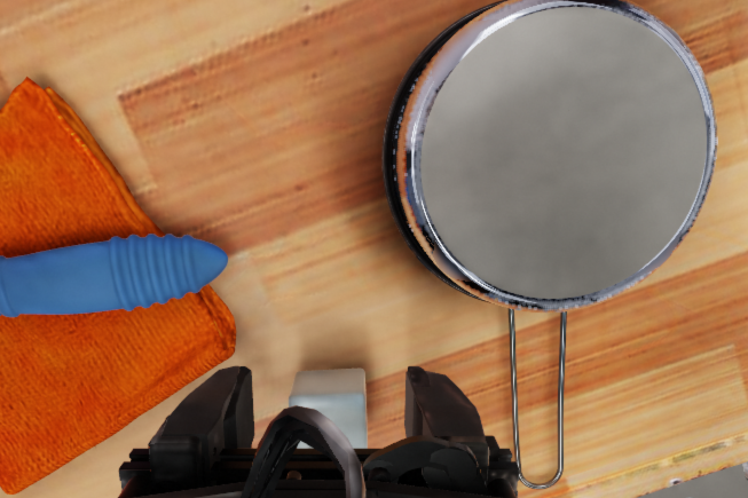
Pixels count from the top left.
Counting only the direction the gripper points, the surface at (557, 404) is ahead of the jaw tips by 0.7 inches.
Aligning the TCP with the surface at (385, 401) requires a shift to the right.
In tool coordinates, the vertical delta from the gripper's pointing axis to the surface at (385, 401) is 0.4 inches down.
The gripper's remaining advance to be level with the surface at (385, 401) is 0.7 inches.
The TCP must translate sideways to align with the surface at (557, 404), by 3.2 inches right.
